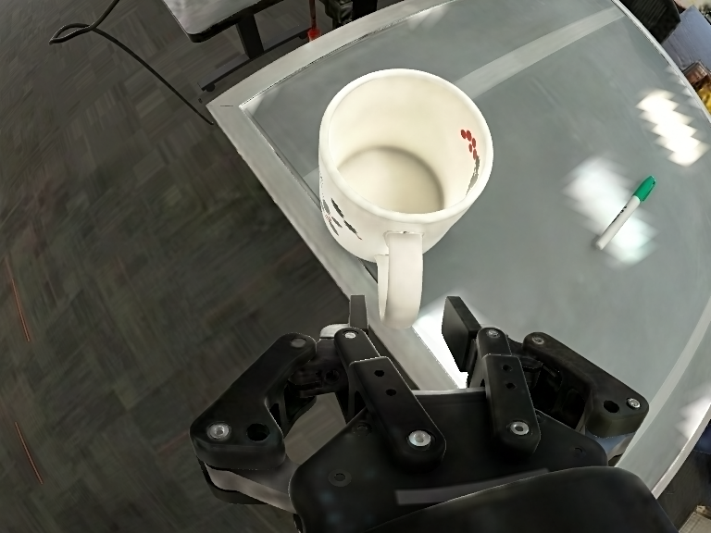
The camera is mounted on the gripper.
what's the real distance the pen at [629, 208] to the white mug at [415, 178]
22.5 centimeters
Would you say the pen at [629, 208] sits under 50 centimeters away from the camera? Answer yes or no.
Yes
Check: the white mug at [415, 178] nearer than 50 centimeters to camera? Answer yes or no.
Yes
